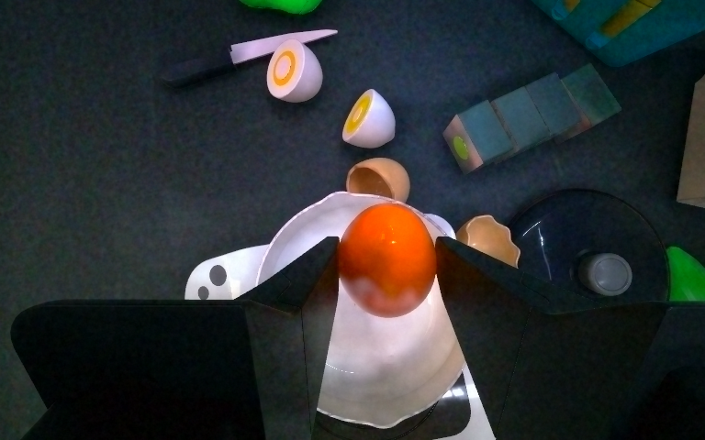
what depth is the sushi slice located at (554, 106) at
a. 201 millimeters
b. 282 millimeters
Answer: a. 201 millimeters
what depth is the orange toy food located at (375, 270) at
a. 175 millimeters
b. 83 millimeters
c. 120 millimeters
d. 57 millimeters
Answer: b. 83 millimeters
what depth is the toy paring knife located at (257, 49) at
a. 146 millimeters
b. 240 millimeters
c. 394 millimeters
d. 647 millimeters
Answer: b. 240 millimeters
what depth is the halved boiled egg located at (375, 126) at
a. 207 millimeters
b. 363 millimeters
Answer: a. 207 millimeters
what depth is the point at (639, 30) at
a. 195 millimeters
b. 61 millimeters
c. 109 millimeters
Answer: a. 195 millimeters
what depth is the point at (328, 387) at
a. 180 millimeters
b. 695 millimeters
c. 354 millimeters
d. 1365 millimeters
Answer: a. 180 millimeters
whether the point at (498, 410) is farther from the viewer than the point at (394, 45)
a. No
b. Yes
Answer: a. No
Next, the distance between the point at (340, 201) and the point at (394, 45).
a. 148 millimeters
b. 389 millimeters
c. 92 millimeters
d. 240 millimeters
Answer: a. 148 millimeters
